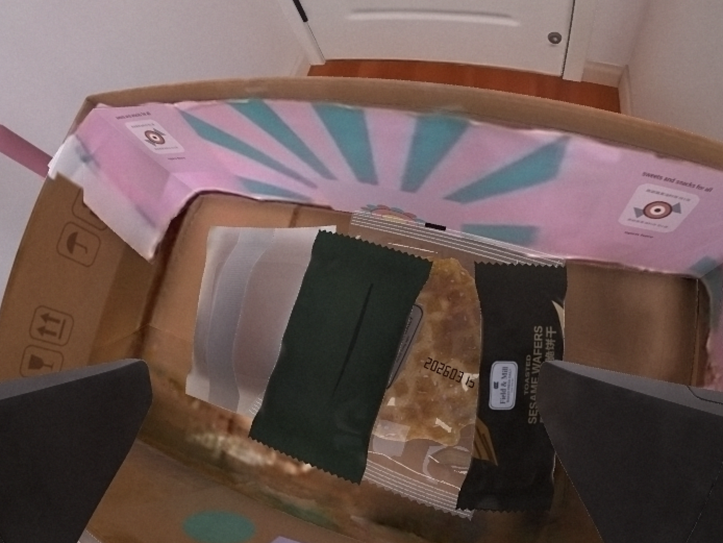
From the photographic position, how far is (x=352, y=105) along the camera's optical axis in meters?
0.13

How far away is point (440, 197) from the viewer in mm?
168

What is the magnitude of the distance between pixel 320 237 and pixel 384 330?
0.177 feet

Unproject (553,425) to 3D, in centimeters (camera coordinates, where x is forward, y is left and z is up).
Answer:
(7.4, -3.9, -3.2)

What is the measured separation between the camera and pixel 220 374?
19.3 cm

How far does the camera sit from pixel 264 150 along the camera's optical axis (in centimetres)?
17.5

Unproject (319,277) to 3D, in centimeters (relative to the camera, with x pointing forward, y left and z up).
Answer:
(16.9, 1.7, -0.3)

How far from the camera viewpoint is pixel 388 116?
129mm

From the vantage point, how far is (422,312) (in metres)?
0.16

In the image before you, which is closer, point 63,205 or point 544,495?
point 544,495

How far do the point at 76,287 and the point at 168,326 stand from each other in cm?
6.5

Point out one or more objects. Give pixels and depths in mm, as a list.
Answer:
- black cracker packet [508, 302]: 152 mm
- green cracker packet [329, 392]: 152 mm

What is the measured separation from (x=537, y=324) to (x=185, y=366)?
0.19m

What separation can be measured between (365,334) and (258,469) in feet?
0.34

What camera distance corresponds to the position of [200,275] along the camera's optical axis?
23.7 cm

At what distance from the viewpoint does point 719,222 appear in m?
0.11

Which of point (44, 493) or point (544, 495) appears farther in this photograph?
point (544, 495)

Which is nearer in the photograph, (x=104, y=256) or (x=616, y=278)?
(x=616, y=278)
